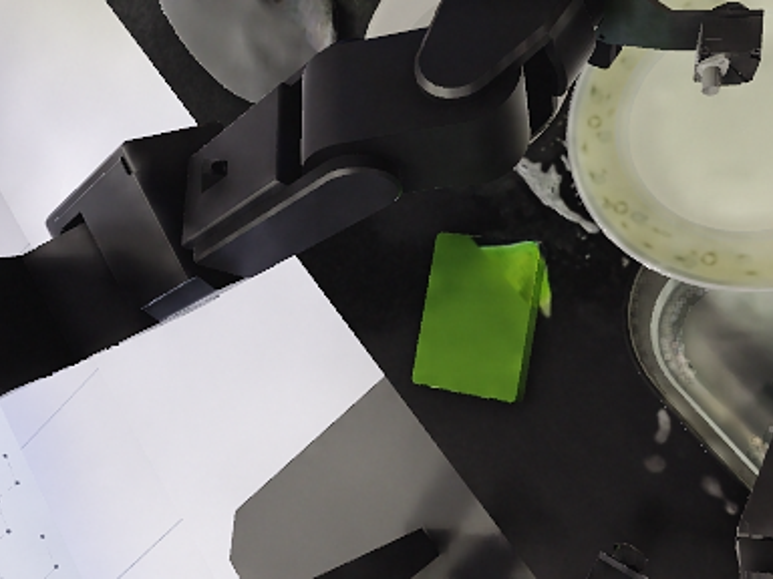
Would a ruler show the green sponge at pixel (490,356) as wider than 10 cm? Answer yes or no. no
